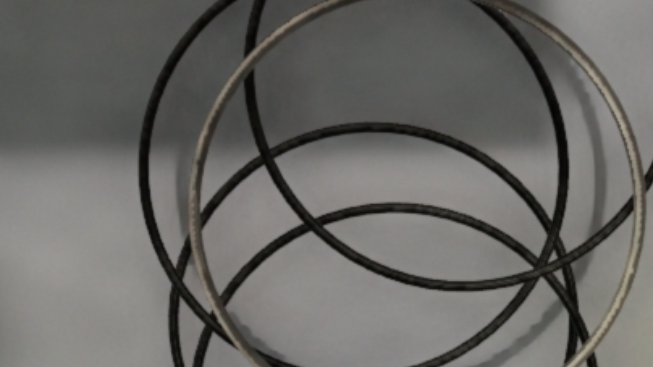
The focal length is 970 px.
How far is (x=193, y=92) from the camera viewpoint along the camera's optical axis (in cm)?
14.0

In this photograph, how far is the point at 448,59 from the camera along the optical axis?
13.7 cm

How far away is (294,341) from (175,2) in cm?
5.2

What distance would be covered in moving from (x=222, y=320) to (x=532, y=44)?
58mm

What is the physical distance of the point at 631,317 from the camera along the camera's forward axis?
140 millimetres

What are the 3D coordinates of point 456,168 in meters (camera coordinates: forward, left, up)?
(0.139, -0.019, 0.002)

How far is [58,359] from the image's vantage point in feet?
0.481

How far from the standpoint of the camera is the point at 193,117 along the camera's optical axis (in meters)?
0.140

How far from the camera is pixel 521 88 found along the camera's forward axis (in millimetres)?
137

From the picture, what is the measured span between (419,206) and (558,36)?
0.030 m

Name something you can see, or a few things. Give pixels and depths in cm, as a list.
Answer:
- silver wire ring (594, 338): 13.1 cm
- dark wire rings (408, 207): 13.6 cm

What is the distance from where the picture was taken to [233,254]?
0.143 metres

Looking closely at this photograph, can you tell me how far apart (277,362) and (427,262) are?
0.026m

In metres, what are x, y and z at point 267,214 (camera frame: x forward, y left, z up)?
(0.141, 0.009, -0.004)

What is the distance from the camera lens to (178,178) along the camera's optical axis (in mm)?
141
